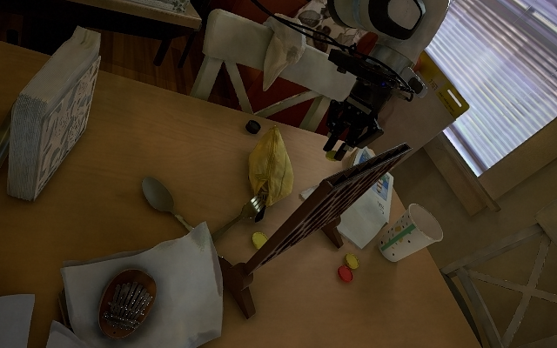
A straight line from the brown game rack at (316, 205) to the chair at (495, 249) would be 114.3cm long.
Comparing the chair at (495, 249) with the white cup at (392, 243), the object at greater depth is the chair.
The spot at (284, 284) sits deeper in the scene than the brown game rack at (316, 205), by 18.1cm.
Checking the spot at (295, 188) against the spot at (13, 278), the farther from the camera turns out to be the spot at (295, 188).
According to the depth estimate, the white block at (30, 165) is 41.6cm from the camera.
